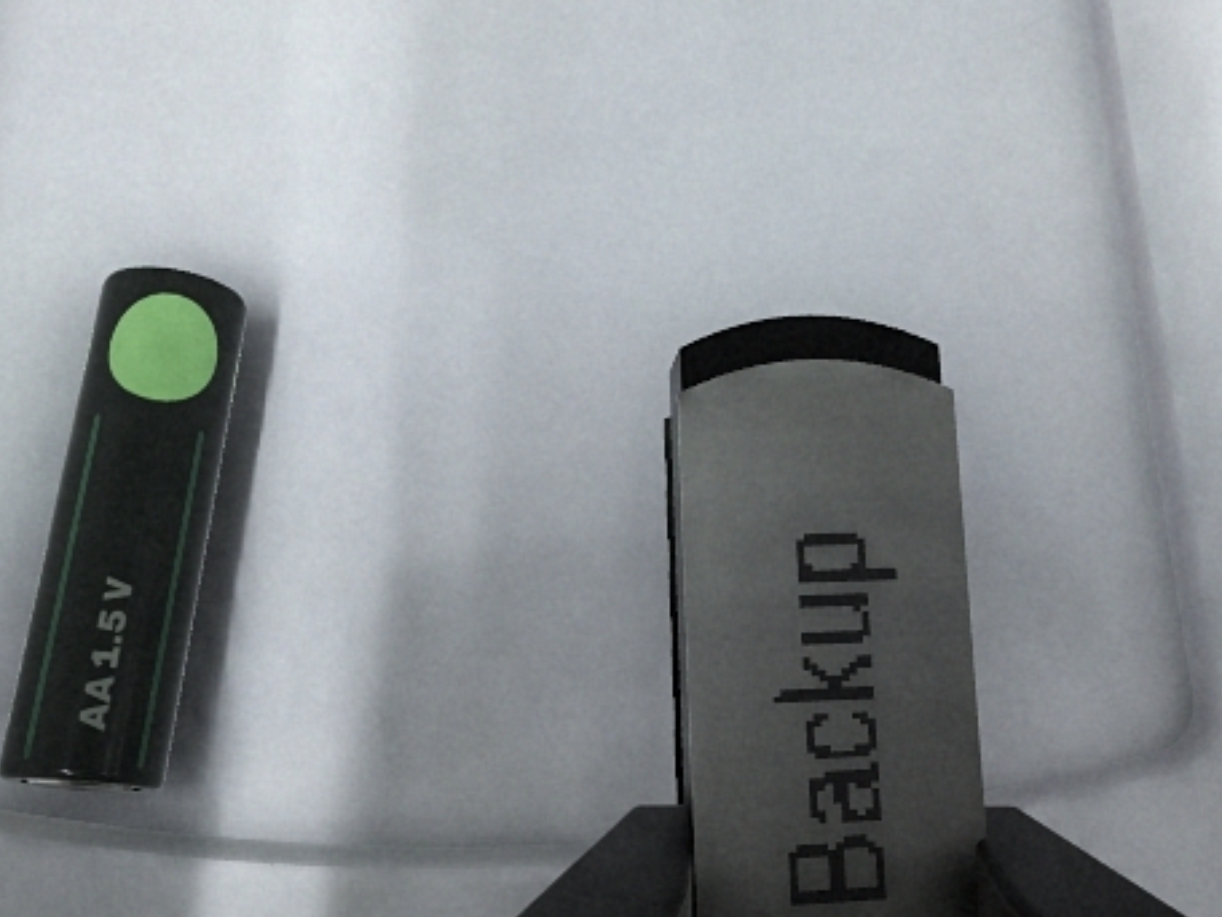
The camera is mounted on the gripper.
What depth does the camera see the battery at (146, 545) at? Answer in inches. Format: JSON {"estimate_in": 5.2}
